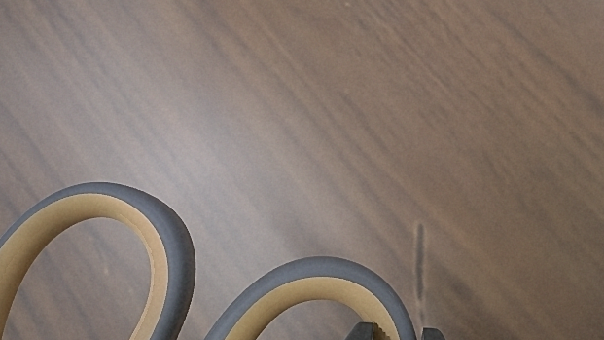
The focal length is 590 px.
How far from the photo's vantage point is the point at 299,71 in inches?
7.54

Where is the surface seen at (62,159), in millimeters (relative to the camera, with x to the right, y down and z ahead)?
(-76, -4, 200)

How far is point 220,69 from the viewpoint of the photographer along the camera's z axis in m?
0.20

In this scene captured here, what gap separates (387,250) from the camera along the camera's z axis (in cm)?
17.9

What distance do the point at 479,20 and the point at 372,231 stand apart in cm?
7.6

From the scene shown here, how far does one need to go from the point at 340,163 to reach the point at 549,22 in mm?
82

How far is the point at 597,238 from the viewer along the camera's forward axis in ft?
0.56

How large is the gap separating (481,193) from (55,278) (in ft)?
0.44

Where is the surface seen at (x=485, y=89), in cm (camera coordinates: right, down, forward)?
(5.9, -2.6, 18.1)

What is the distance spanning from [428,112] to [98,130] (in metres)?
0.11

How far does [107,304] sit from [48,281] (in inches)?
0.81

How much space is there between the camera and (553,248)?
0.562ft

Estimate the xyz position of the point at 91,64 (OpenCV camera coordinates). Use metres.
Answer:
(-0.069, -0.036, 0.203)

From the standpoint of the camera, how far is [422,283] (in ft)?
0.58

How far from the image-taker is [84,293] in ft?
0.63

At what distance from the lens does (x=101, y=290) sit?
191 millimetres

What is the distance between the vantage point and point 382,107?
18.6 cm
